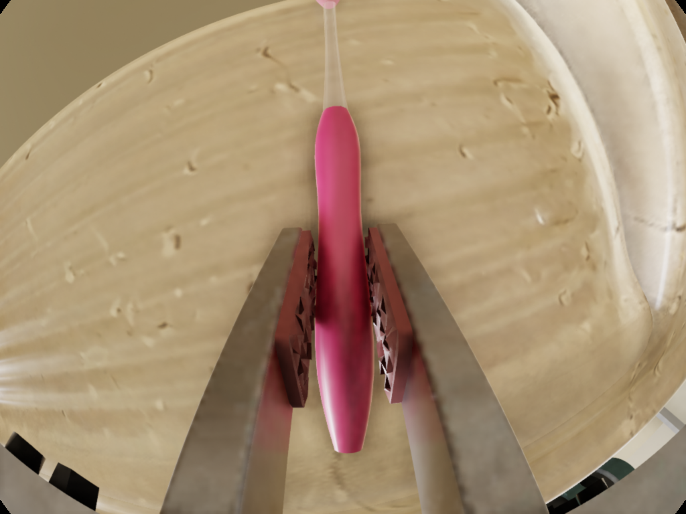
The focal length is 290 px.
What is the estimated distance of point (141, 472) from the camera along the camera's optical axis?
7.4 centimetres

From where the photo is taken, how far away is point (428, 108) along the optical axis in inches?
3.71

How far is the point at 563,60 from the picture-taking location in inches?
3.55

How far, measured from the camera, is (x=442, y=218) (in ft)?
0.307

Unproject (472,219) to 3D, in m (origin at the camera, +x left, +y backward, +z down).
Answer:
(-0.045, -0.094, -0.013)

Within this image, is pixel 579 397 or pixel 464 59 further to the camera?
pixel 464 59

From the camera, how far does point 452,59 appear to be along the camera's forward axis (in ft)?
0.311

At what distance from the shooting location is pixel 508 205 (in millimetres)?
94

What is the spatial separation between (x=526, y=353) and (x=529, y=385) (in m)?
0.012

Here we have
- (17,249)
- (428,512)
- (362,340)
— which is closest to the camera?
(428,512)

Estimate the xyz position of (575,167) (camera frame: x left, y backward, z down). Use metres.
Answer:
(-0.102, -0.094, -0.039)

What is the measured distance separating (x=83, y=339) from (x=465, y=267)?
16.2cm

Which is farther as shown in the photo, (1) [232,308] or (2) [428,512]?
(1) [232,308]

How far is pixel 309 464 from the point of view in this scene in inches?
3.00

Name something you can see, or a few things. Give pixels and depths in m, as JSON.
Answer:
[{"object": "pink toothbrush", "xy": [344, 292], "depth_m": 0.063}]

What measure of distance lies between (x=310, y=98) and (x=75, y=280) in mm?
128

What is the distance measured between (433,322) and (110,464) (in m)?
0.146

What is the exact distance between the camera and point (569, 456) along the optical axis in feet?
0.228
